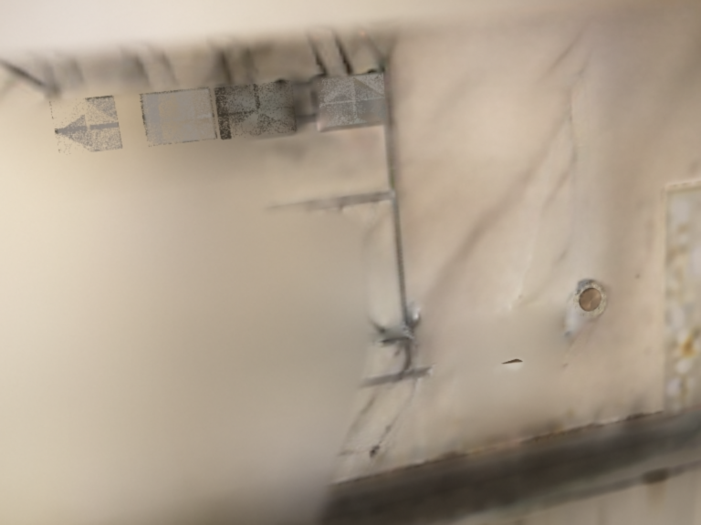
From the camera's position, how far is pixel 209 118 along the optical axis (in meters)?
0.58

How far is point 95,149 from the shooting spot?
56.8 cm

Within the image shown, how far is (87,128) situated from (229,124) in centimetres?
10.6

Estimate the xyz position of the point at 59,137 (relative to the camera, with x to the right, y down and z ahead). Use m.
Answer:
(-0.216, -0.093, 0.560)

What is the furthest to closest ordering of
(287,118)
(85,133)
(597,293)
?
(597,293) > (287,118) > (85,133)

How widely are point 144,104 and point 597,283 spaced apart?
43.7cm

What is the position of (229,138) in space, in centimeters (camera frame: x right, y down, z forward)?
(-9.5, -9.8, 59.2)

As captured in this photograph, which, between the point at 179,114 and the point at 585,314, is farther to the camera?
the point at 585,314

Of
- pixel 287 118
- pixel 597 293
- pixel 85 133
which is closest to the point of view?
pixel 85 133

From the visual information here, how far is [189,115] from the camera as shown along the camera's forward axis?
22.85 inches

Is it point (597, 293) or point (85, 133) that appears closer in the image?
point (85, 133)

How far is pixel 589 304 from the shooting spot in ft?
2.33

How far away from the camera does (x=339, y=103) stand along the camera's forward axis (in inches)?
23.95

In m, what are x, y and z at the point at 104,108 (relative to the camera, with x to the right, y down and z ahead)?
(-0.184, -0.116, 0.563)

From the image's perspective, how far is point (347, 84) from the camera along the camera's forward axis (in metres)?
0.61

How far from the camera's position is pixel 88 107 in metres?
0.56

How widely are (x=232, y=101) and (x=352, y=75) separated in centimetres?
9.9

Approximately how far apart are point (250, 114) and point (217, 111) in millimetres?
26

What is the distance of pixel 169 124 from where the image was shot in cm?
57.8

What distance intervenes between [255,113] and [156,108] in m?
0.07

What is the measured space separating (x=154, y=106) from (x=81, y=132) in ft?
0.19

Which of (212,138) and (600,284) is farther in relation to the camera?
(600,284)

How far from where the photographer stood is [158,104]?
573mm
